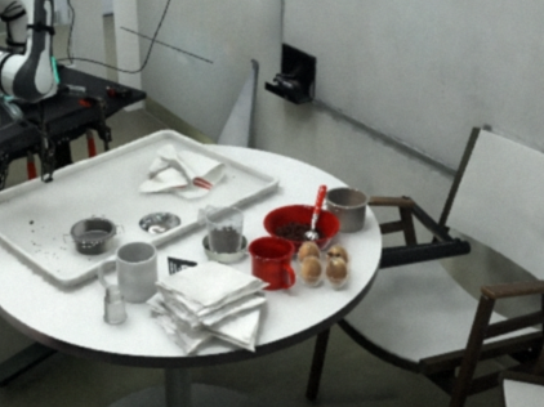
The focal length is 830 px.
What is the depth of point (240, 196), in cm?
202.7
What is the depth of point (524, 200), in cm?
218.6
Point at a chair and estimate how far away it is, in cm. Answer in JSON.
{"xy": [445, 325], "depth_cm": 212.2}
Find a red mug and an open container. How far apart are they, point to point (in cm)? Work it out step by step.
Red mug: at (275, 265), depth ≈ 164.3 cm
Open container: at (346, 204), depth ≈ 192.9 cm
Offset across the image ≈ 21.2 cm
Depth offset = 192.9 − 164.3 = 28.6 cm
Straight-line distance = √(offset across the image² + depth offset²) = √(21.2² + 28.6²) = 35.6 cm
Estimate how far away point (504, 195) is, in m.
2.237
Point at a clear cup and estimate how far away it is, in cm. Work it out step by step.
Pixel: (230, 235)
Edge pixels: (218, 252), (221, 206)
Size in the image = √((221 − 218)² + (252 − 206)²) = 46 px
Actual size ≈ 10.4 cm
Depth = focal length × actual size ÷ size in the image = 830 × 10.4 ÷ 46 = 187.7 cm
